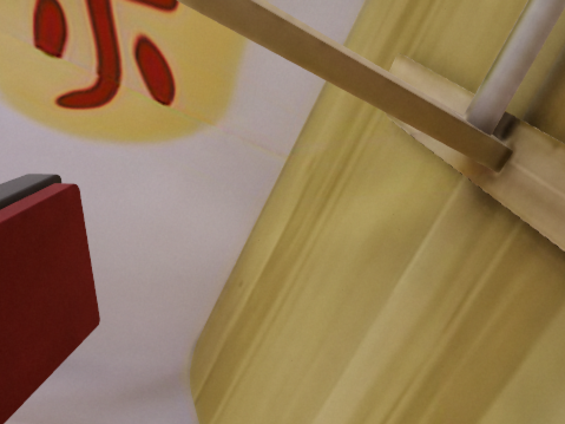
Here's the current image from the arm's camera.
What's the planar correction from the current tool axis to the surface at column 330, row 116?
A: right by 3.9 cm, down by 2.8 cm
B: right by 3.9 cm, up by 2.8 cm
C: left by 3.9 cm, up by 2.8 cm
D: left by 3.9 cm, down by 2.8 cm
D

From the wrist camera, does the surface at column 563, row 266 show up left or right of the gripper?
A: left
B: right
B

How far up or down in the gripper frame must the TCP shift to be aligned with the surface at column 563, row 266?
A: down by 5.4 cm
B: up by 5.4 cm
A

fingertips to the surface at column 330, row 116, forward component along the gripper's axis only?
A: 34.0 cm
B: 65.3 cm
A

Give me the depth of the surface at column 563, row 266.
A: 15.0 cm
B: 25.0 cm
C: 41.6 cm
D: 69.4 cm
B

